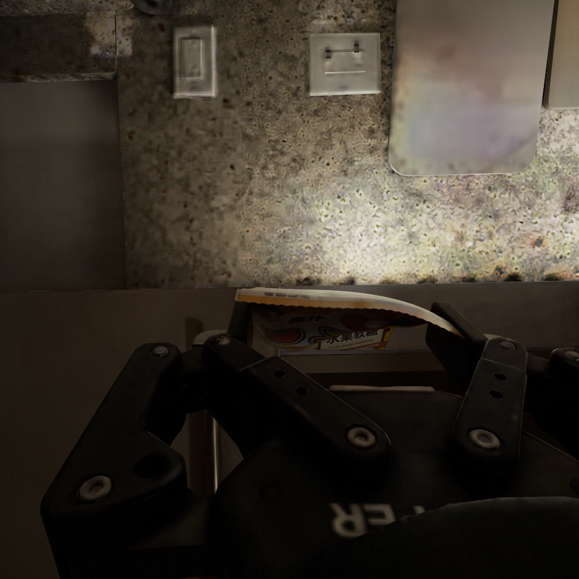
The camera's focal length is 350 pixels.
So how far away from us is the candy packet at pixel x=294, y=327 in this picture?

Somewhere near 156 millimeters.

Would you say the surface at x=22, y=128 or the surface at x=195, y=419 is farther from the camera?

The surface at x=22, y=128 sits farther back.

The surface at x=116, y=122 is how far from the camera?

It's 617 millimeters away.

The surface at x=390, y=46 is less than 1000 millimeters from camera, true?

Yes

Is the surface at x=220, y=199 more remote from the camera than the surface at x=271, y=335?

Yes

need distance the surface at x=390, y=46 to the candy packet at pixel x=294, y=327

They're about 619 millimeters apart.

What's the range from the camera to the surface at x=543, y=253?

Somewhere near 578 millimeters.

